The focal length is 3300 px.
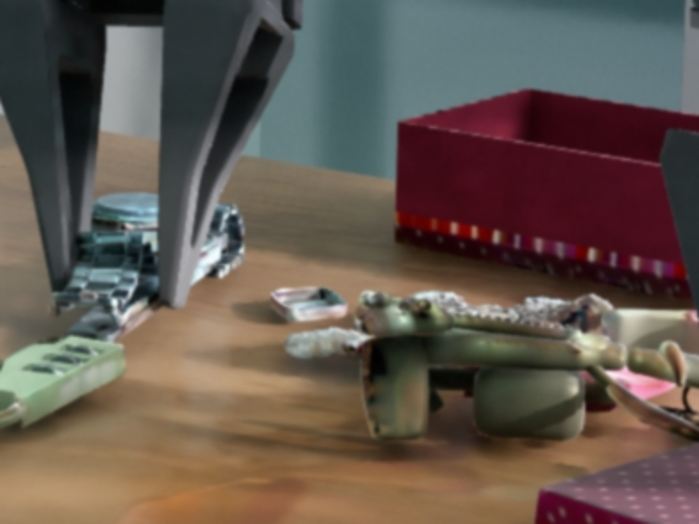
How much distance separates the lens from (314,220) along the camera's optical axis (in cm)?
92.8

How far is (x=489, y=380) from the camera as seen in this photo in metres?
0.720

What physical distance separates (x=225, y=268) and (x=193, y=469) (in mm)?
154

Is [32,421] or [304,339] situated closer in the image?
[32,421]

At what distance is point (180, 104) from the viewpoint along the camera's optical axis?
30.82 inches

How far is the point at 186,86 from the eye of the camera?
0.781 meters

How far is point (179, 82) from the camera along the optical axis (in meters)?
0.781

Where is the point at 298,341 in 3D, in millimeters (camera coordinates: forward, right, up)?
(782, -12, -19)

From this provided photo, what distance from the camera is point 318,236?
2.984 ft

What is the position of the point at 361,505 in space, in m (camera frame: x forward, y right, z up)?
(0.681, 0.002, -0.050)

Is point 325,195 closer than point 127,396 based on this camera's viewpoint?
No

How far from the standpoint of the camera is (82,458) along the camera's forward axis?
70.8 cm

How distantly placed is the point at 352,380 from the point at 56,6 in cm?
11.7

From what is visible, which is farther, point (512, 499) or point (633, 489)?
point (512, 499)

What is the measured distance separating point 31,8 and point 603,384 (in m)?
0.170

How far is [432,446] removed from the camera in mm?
722

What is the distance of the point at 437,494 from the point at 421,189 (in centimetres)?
21.2
